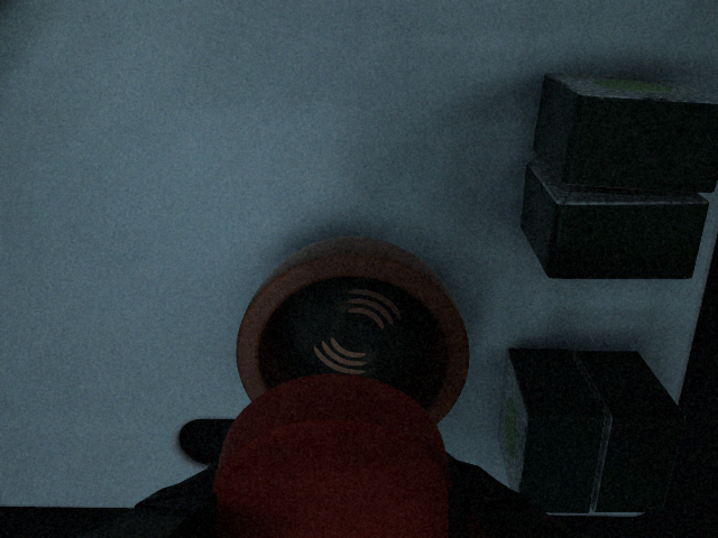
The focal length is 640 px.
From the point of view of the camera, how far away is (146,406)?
0.230 meters

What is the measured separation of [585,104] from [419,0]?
5.6cm

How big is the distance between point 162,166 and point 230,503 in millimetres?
107

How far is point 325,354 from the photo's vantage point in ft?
0.668

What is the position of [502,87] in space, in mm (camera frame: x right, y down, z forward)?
(40, -51, 181)

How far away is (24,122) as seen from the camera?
18.8 cm

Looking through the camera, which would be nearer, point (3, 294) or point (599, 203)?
point (599, 203)

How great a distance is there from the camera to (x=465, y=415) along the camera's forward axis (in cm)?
22.8

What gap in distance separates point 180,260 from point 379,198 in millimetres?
67

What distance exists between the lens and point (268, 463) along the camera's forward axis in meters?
0.123

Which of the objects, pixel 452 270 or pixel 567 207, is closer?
pixel 567 207

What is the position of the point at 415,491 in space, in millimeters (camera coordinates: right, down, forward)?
(11, 44, 127)

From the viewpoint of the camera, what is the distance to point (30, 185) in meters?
0.196

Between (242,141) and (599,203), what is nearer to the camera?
(599,203)

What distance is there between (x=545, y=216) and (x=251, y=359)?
9.0 cm

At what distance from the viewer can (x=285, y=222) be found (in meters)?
0.199

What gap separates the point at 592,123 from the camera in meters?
0.148
